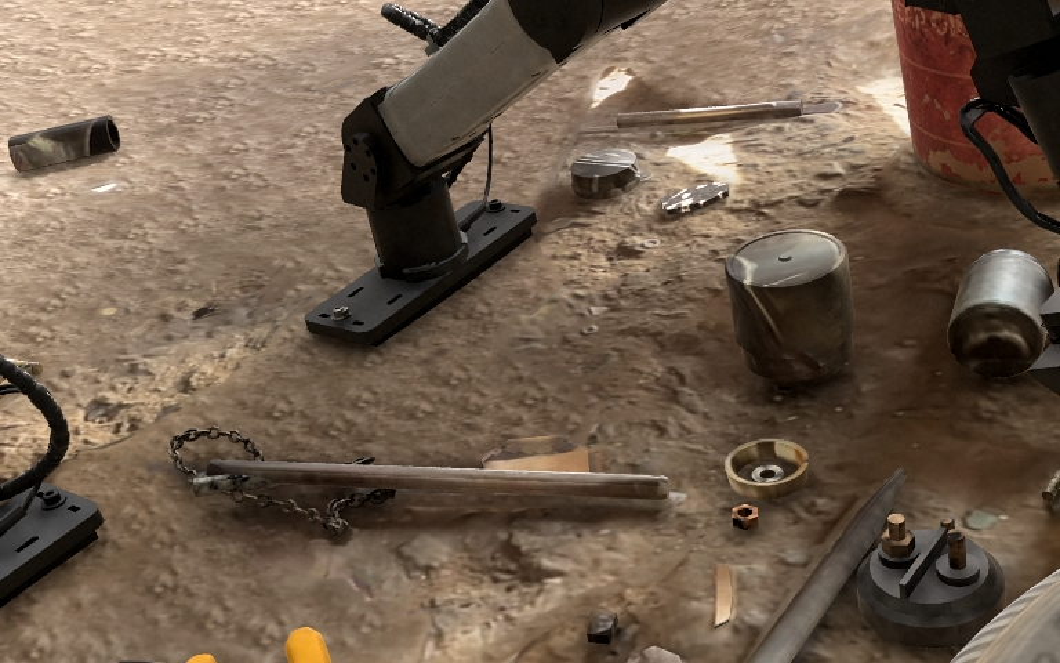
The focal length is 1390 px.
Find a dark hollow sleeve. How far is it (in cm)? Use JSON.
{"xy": [71, 136], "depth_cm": 147.4}
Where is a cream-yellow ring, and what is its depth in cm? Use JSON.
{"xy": [755, 450], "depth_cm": 76.4}
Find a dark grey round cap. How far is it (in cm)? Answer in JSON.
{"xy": [946, 597], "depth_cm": 60.7}
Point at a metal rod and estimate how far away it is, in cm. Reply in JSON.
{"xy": [371, 477], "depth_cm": 79.0}
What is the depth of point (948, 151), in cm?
98.7
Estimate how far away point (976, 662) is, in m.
0.433
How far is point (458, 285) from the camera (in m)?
1.028
